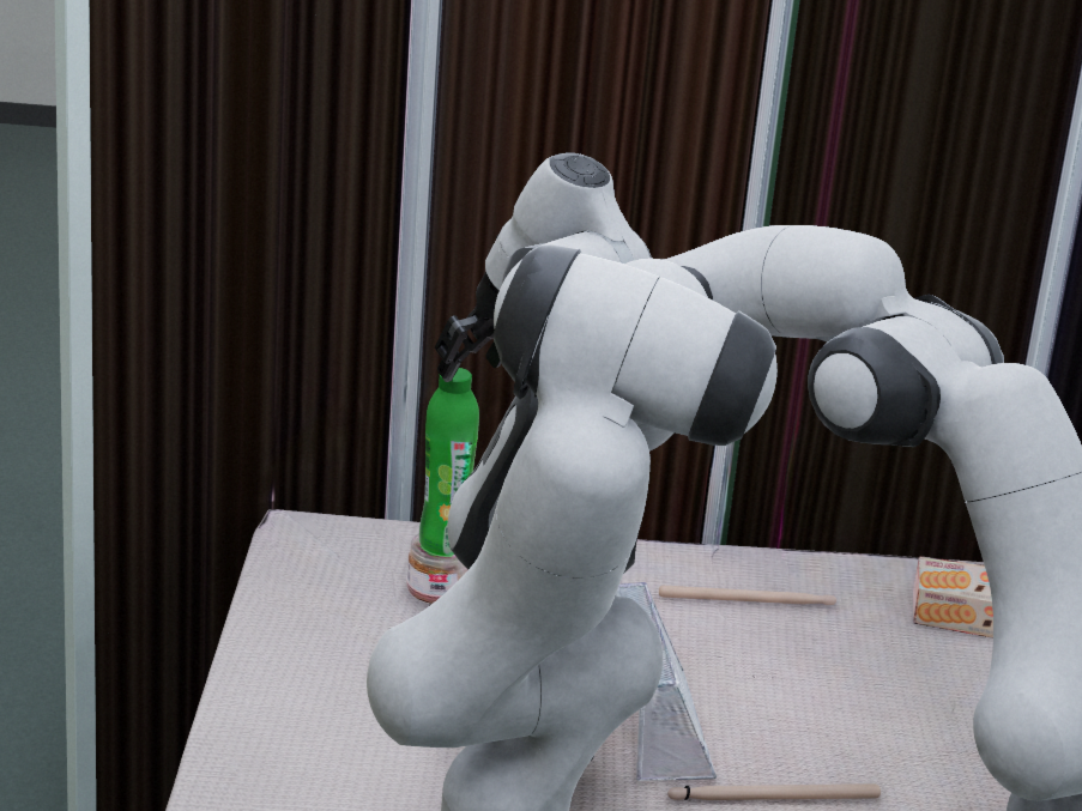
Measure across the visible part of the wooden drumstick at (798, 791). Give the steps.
Physical size ≈ 23.6 cm
Edges: (667, 793), (880, 790)
Apparent size = √((880 − 667)² + (793 − 790)²) = 213 px
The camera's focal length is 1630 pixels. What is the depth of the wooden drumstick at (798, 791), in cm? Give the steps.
Depth = focal length × physical size / apparent size = 1630 × 23.6 / 213 = 180.6 cm
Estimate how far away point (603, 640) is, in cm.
135.2
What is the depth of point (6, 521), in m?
3.42
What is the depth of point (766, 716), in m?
1.90
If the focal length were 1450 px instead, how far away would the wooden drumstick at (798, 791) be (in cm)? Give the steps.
Depth = focal length × physical size / apparent size = 1450 × 23.6 / 213 = 160.7 cm
